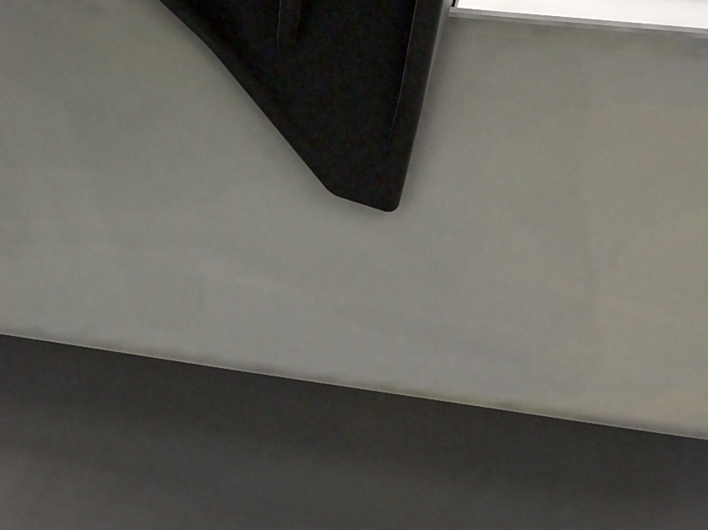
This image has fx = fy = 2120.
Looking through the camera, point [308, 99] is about fourteen inches away.
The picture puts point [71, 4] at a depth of fourteen inches.
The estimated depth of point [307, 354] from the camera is sixteen inches.
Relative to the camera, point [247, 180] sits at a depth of fifteen inches.
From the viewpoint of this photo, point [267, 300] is fifteen inches away.
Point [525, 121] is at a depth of fourteen inches.
